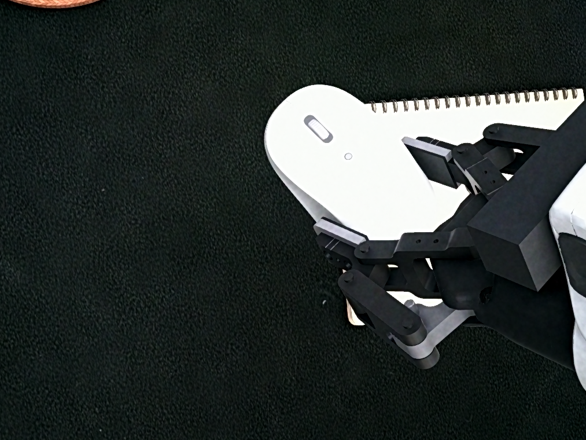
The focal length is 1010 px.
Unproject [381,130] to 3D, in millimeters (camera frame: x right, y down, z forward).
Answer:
(46, -46, 522)

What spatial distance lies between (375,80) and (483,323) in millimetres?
321

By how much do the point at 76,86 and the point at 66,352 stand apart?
172 mm

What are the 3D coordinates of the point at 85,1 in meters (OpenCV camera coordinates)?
(-0.135, -0.142, 0.655)

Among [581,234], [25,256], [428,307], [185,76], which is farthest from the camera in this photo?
[185,76]

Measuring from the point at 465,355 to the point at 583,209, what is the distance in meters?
0.408

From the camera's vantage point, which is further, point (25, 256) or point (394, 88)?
point (394, 88)

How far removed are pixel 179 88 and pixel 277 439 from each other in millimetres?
246

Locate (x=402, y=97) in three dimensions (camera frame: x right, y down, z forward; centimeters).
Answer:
(8.0, -8.9, 73.4)

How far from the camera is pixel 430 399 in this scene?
0.720m

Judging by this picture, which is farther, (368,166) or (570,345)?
(368,166)

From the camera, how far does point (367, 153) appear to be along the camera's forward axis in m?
0.516

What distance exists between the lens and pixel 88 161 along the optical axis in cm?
65.4

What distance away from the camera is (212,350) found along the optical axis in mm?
671

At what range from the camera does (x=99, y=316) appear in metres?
0.648

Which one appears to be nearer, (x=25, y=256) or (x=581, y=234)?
(x=581, y=234)

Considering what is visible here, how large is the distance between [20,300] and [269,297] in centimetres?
16.5

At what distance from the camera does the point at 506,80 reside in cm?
76.4

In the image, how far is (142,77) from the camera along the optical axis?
0.671 m

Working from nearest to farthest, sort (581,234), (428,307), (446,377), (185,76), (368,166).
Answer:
1. (581,234)
2. (428,307)
3. (368,166)
4. (185,76)
5. (446,377)

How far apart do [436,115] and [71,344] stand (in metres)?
0.304

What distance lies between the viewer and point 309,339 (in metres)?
0.694

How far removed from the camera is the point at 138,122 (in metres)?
0.667
